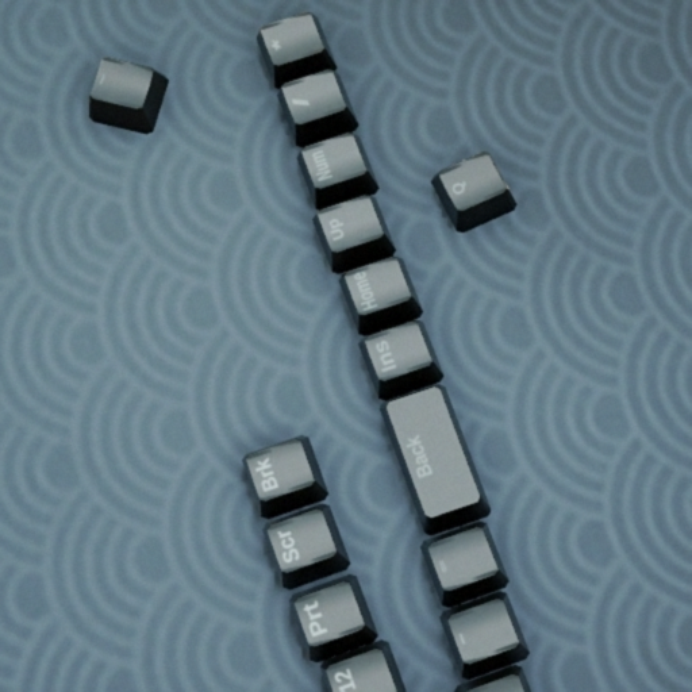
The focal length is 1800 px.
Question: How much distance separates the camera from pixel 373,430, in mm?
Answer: Approximately 463 millimeters

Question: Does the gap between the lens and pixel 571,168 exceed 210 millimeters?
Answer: Yes

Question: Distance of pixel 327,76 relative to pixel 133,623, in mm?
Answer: Approximately 153 millimeters

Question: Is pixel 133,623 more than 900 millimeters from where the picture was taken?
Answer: No

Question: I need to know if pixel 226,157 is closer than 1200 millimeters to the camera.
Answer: Yes

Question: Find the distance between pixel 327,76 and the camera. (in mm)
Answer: Approximately 482 millimeters

